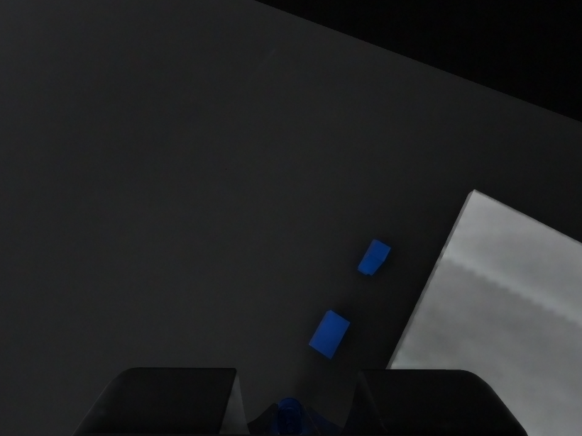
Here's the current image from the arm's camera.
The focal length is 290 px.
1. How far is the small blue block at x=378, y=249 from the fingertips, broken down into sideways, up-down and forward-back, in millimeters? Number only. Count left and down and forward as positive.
-50, -66, +44
